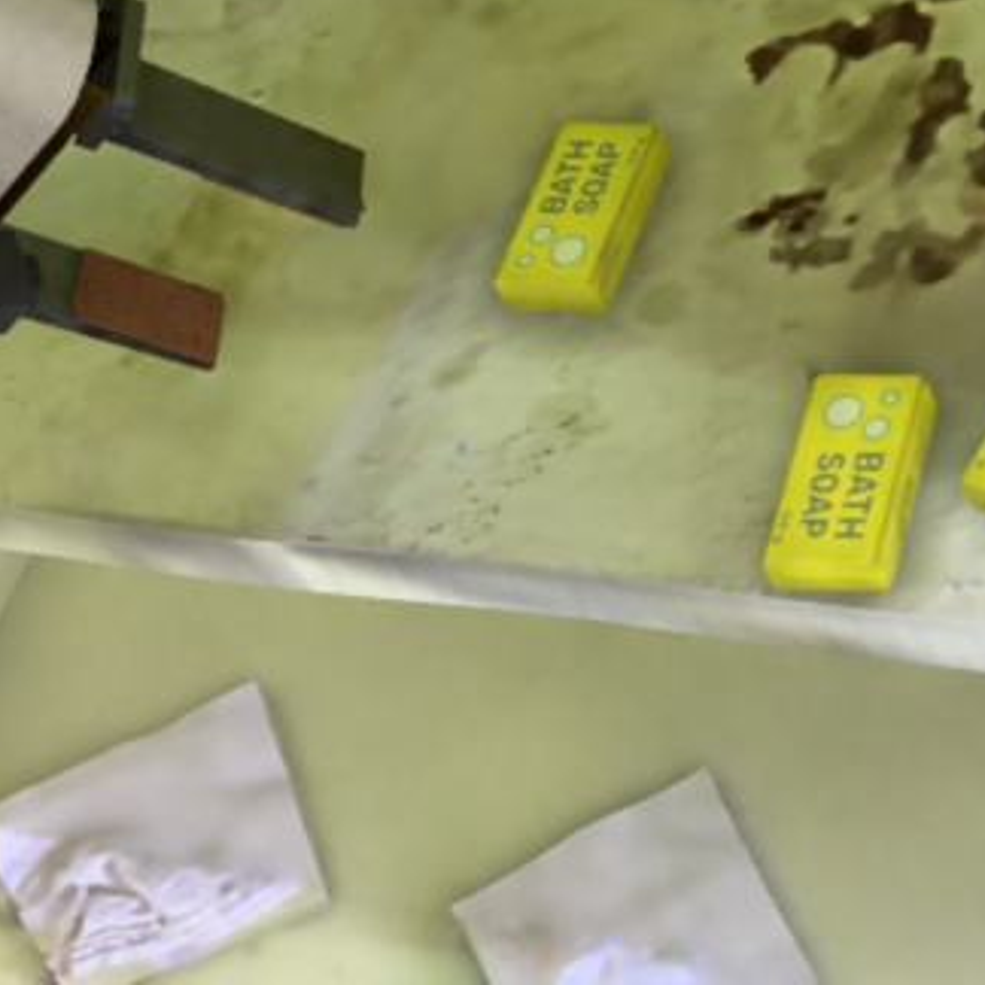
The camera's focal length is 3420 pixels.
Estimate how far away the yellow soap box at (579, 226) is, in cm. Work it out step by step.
Actual size ≈ 7.0 cm
Endpoints: (543, 310), (623, 124)
Size in pixels = √((623 − 543)² + (310 − 124)²) = 202 px
Distance = focal length × actual size ÷ size in pixels = 3420 × 7.0 ÷ 202 = 118.5 cm
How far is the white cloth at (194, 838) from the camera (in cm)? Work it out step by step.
Actual size ≈ 14.1 cm
Endpoints: (22, 920), (297, 790)
Size in pixels = √((297 − 22)² + (920 − 790)²) = 304 px
Distance = focal length × actual size ÷ size in pixels = 3420 × 14.1 ÷ 304 = 158.6 cm
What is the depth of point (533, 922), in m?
1.511
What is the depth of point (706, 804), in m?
1.520
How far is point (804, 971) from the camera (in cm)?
145.8
